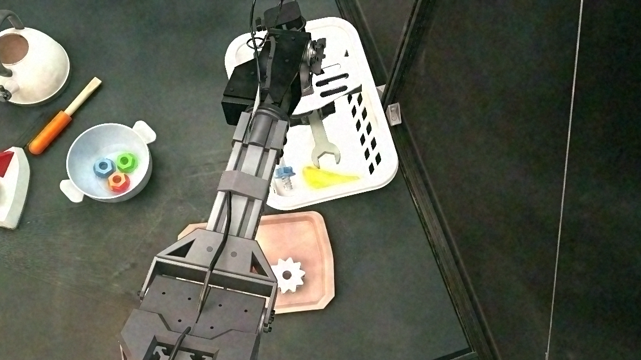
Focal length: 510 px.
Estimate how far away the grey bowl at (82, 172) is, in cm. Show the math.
Real size ~ 12.4 cm
Opposite edges: (66, 161), (152, 161)
Size in pixels = 152 - 66 = 86 px
Distance from the camera = focal length * real size / size in pixels = 510 * 12.4 / 86 = 73.5 cm
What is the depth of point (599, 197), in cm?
41.8
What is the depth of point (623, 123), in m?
0.37
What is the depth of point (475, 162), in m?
0.62
